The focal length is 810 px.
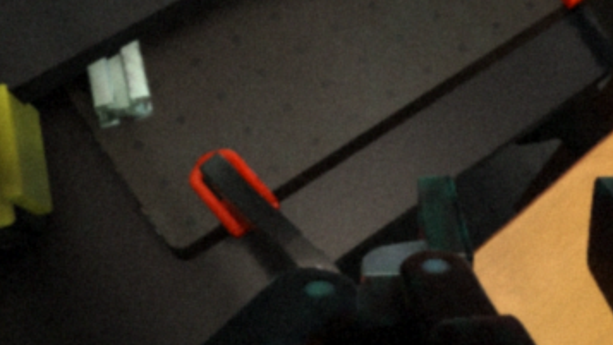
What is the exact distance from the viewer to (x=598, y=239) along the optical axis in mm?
163

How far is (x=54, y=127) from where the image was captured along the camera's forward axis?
1.460 feet

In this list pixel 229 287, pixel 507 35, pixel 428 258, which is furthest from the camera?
pixel 507 35

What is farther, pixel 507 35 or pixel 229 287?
pixel 507 35

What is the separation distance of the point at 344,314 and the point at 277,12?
1.174ft

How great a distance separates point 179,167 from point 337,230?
0.09 meters

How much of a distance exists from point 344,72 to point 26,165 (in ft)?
0.55

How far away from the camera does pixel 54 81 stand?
409mm

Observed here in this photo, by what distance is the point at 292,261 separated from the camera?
371mm

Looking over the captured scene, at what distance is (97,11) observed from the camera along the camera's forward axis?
410 millimetres

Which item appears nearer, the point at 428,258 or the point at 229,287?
the point at 428,258

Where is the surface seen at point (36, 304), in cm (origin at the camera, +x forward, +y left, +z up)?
(41.0, 13.2, -6.5)

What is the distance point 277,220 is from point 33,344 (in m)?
0.14

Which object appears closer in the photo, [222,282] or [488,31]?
[222,282]

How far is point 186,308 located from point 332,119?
4.86 inches

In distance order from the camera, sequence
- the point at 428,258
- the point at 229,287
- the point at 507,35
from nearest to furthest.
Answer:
the point at 428,258 < the point at 229,287 < the point at 507,35

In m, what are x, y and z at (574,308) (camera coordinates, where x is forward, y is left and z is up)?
(0.305, -0.103, -0.052)

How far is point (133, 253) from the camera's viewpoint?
0.42 meters

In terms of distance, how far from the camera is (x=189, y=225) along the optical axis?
1.350 feet

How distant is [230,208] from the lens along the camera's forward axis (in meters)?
0.41

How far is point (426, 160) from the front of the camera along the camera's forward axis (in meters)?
0.44

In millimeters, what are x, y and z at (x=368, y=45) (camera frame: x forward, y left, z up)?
(449, -35, 71)
